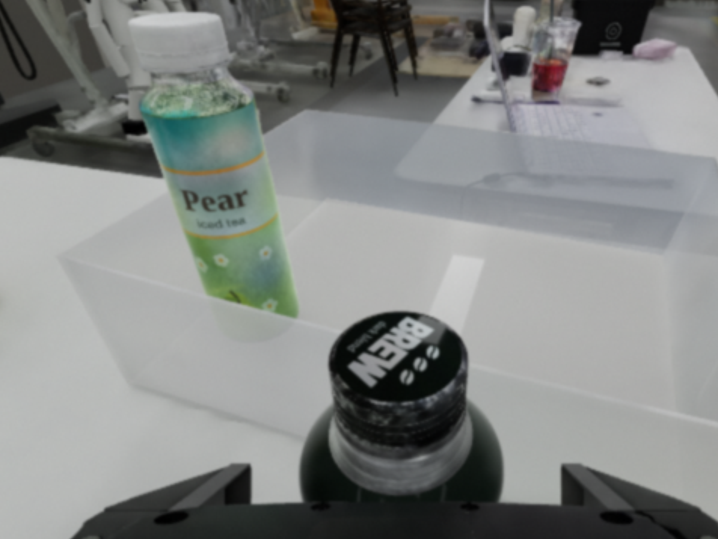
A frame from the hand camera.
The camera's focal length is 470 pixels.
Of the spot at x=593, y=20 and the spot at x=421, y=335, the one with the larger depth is the spot at x=593, y=20.
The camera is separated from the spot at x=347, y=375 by 0.11m.
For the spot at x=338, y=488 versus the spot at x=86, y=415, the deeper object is the spot at x=86, y=415.
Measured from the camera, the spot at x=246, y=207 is 0.27m away.
